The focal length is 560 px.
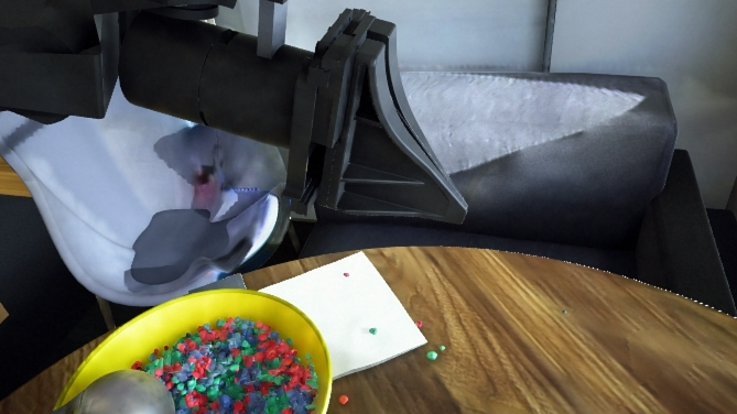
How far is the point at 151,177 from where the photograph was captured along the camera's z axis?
1941 millimetres

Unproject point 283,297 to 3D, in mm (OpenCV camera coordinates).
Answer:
(-75, 80, 492)

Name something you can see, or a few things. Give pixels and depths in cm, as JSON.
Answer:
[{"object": "silver serving spoon", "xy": [134, 413], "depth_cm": 33.0}]

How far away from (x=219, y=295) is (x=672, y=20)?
1537 millimetres

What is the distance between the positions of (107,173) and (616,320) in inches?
68.77

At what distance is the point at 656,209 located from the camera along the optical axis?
1334 millimetres

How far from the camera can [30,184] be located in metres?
1.50

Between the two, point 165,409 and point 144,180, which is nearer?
point 165,409

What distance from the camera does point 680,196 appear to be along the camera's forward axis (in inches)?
53.17

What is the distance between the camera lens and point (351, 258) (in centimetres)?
52.6

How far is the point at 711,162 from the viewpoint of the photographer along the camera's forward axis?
1.72 m

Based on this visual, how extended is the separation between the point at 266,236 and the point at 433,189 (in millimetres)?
1406

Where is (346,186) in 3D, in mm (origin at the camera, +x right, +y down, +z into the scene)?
(-13, -12, 336)

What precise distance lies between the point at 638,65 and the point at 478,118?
57.4 centimetres

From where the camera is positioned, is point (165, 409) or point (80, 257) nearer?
point (165, 409)

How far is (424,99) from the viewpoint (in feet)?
4.75

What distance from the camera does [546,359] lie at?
1.384 ft

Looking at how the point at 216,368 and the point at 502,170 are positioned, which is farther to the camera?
the point at 502,170
